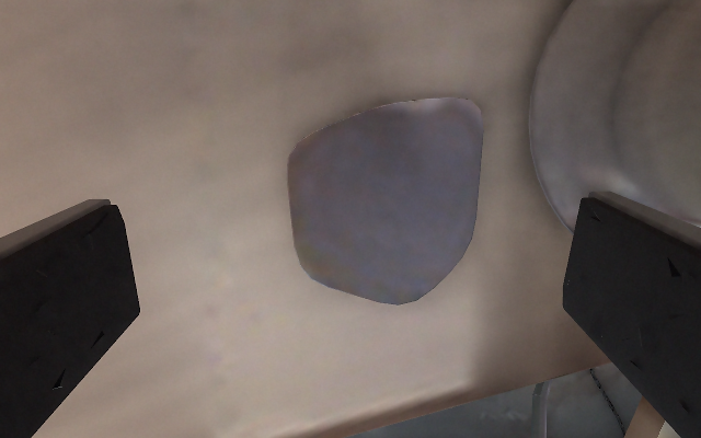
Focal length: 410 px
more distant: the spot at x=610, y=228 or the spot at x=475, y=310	The spot at x=475, y=310
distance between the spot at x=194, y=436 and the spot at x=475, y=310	122 millimetres
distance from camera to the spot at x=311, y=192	147 millimetres
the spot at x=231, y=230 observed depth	152 millimetres
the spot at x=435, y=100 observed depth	141 millimetres
